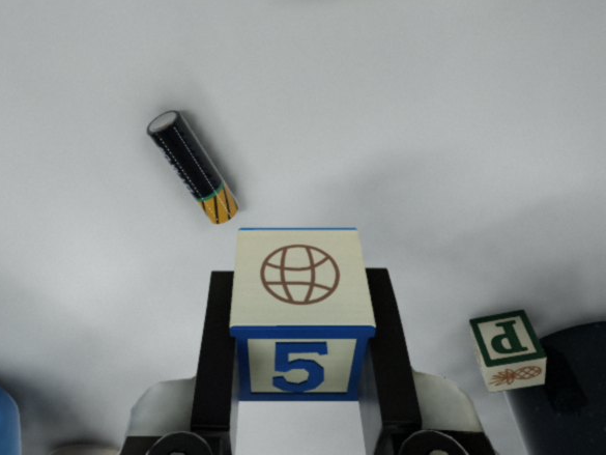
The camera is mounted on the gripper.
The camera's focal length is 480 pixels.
Along the approach axis only, how far from the fingertips to the aa battery seen at (173, 135)?
A) 7.2 cm B) 63.1 cm C) 14.8 cm D) 30.6 cm
Answer: A) 7.2 cm
Horizontal alignment with the aa battery seen at (173, 135) requires moving which way, left or right?
A) right B) left
Answer: B) left
